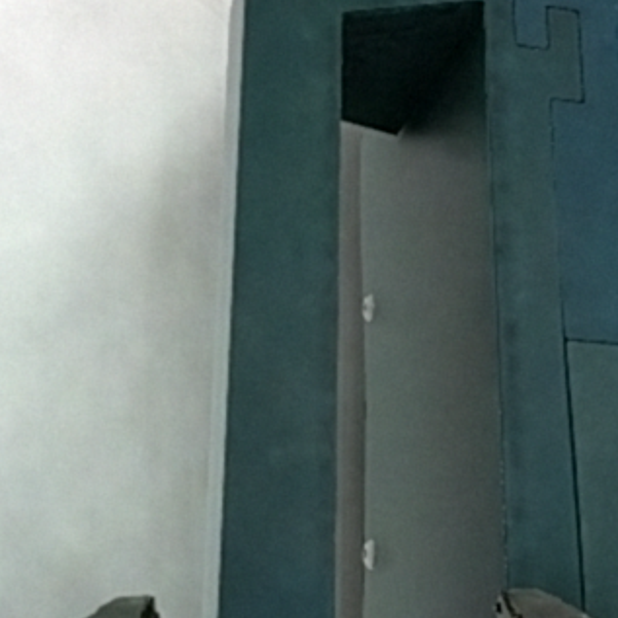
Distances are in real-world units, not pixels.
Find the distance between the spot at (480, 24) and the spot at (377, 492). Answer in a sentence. The segment joining the spot at (480, 24) and the spot at (377, 492) has a length of 8.9 cm.
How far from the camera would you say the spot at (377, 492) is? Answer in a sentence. The estimated depth of the spot at (377, 492) from the camera is 18.8 cm.
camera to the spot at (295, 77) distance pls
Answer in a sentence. The estimated depth of the spot at (295, 77) from the camera is 13.9 cm.
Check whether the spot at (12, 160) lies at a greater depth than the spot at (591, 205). yes
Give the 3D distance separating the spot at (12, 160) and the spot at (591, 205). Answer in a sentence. The distance from the spot at (12, 160) to the spot at (591, 205) is 13.4 cm.
